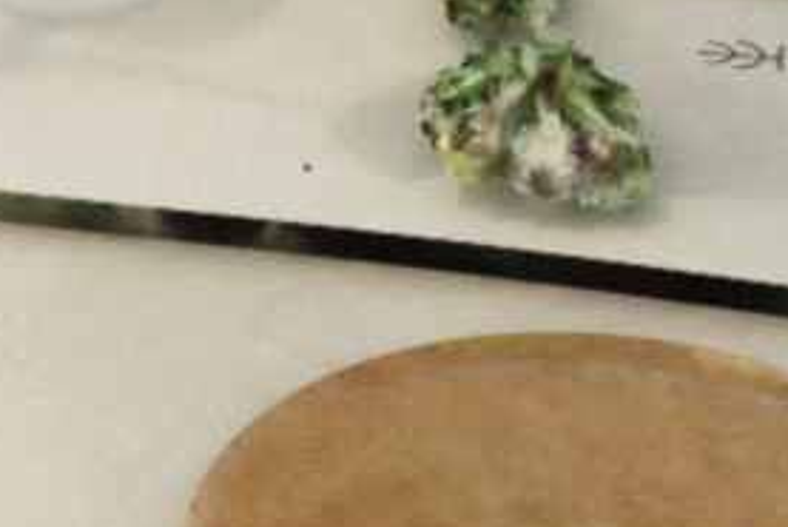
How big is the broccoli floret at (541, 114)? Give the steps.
Physical span ≈ 5.5 cm
Endpoints: (421, 108), (642, 120)
Span in pixels = √((642 - 421)² + (120 - 108)²) = 221 px
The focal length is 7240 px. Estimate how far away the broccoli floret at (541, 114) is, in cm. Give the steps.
Distance from the camera = focal length · physical span / span in pixels = 7240 · 5.5 / 221 = 180.2 cm
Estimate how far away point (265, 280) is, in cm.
178.7
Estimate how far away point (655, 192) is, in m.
1.810
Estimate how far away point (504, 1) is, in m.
1.872
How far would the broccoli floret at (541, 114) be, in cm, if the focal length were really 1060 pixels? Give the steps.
Distance from the camera = focal length · physical span / span in pixels = 1060 · 5.5 / 221 = 26.4 cm
